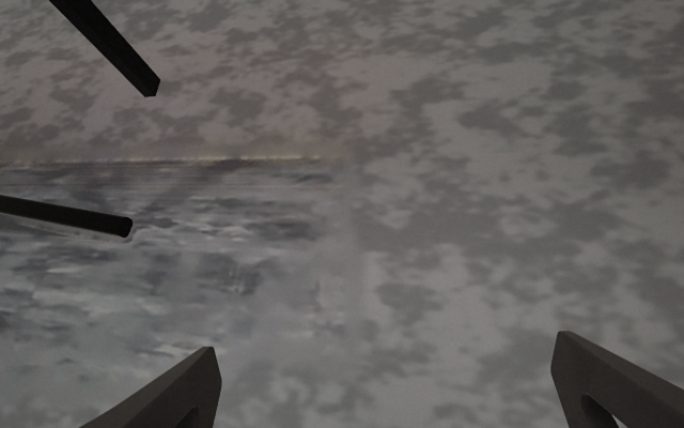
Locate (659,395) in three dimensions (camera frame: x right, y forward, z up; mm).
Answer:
(54, 69, -31)

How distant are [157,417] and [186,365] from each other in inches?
0.62

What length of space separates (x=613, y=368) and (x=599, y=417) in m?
0.019

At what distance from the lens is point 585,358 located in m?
0.089

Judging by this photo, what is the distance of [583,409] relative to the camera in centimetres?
9.2

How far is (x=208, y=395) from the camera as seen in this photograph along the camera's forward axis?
10.5 centimetres

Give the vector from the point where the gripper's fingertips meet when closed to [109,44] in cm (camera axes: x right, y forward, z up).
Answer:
(-48.9, 73.1, 38.7)

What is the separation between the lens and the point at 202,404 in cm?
10.1

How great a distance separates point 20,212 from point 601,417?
1.055 m

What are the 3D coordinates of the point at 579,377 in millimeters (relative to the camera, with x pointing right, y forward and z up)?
(54, 92, -37)

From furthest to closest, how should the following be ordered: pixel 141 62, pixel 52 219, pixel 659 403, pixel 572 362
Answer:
pixel 141 62
pixel 52 219
pixel 572 362
pixel 659 403

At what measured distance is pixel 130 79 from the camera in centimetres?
93.1

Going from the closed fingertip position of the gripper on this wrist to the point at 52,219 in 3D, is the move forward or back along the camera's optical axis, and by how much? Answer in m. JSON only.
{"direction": "forward", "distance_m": 0.721}

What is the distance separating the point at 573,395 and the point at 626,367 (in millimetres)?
20

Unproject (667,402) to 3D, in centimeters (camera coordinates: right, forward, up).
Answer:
(5.3, 6.7, -3.1)

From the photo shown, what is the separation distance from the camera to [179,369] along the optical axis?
0.309 feet

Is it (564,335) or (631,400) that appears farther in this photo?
(564,335)

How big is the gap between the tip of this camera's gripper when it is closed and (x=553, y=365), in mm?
44

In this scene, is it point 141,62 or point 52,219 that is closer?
point 52,219

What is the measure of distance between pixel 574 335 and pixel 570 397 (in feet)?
0.048

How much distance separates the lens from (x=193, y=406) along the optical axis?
0.317 feet

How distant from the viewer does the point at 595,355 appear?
8.6cm

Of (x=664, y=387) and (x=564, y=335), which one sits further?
(x=564, y=335)

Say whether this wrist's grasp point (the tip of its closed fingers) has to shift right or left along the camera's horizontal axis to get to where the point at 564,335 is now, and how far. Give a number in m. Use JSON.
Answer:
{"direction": "right", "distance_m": 0.044}

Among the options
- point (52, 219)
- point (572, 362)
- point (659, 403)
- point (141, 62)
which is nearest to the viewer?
point (659, 403)

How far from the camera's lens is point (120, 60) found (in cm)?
87.3
